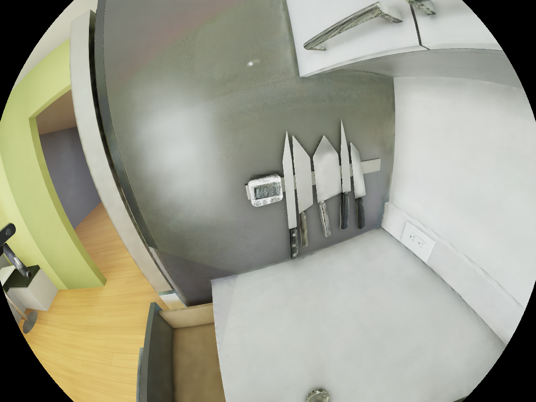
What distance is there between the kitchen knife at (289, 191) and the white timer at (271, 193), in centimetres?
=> 5.3 cm.
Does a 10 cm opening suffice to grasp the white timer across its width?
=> Yes.
